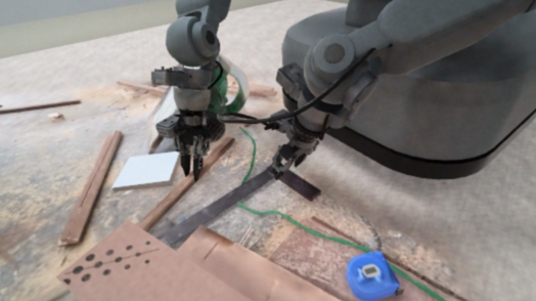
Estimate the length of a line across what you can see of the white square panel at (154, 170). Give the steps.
Real size ≈ 13.9 cm
Endpoints: (119, 174), (177, 168)
Size in pixels = sqrt((177 - 119)^2 + (174 - 168)^2) = 58 px
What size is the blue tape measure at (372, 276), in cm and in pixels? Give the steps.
Real size ≈ 6.8 cm
Endpoints: (348, 283), (392, 271)
Size in pixels = sqrt((392 - 348)^2 + (283 - 271)^2) = 46 px
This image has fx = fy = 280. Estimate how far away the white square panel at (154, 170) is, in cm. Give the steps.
Distance from the camera = focal length * real size / size in pixels = 280 * 13.9 / 58 = 67.1 cm
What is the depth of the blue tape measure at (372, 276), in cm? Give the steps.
Distance from the camera = focal length * real size / size in pixels = 280 * 6.8 / 46 = 41.4 cm
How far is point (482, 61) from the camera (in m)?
0.463
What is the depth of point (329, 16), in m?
0.717
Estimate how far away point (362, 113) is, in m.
0.575
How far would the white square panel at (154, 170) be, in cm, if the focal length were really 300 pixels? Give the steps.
Distance from the camera = focal length * real size / size in pixels = 300 * 13.9 / 58 = 71.9 cm
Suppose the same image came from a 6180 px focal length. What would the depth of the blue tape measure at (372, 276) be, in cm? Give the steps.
Distance from the camera = focal length * real size / size in pixels = 6180 * 6.8 / 46 = 913.6 cm
